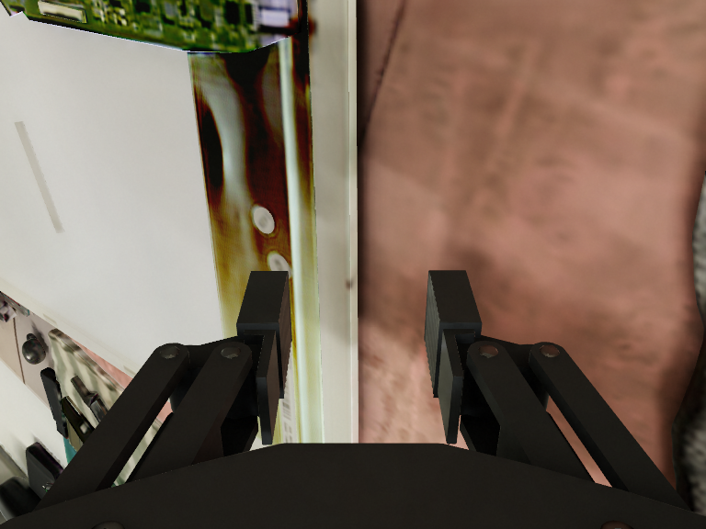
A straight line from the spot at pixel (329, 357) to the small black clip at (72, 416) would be 214 mm long.
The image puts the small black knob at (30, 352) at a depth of 374 mm.
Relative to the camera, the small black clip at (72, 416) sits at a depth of 342 mm.
